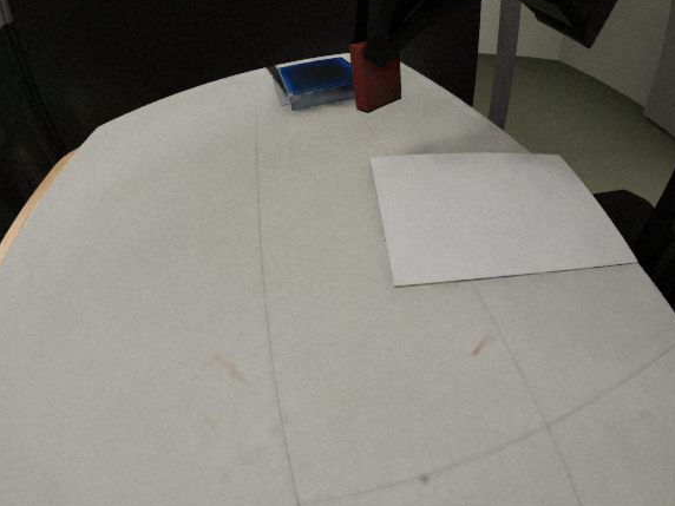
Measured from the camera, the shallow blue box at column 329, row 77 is 32 cm away.
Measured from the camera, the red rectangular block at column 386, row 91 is 19 cm away.
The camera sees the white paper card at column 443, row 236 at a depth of 16 cm.
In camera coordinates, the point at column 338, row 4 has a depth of 107 cm.
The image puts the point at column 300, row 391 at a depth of 11 cm.
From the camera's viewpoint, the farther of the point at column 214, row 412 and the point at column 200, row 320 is the point at column 200, row 320.
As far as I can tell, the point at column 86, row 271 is 18 cm from the camera.
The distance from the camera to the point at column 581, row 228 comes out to 15 cm.
